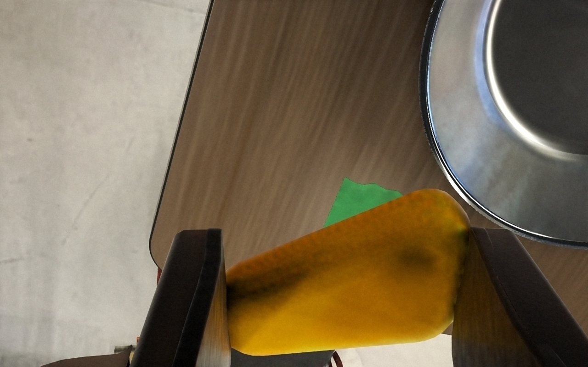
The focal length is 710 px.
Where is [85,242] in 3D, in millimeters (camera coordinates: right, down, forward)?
(-336, 95, 1139)

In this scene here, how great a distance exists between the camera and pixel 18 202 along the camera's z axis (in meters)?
1.089

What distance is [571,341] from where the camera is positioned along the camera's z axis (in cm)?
6.9

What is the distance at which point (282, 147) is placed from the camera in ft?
0.765

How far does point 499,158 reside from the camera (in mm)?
227

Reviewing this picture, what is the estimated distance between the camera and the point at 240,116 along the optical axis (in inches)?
8.90

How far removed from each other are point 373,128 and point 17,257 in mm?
1043

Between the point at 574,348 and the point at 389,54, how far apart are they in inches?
6.23

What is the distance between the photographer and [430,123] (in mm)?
203

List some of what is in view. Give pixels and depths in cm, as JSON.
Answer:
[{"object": "yellow toy", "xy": [356, 262], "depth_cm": 9.5}]

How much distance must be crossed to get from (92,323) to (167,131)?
41.8 centimetres

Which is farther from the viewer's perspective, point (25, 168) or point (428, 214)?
point (25, 168)

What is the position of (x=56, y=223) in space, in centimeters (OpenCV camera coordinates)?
(-37.3, 6.3, 111.5)

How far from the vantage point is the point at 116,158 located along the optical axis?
105.4 cm

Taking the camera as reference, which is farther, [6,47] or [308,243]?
[6,47]

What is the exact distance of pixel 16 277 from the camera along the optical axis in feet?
3.847

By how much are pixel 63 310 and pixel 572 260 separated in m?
1.093
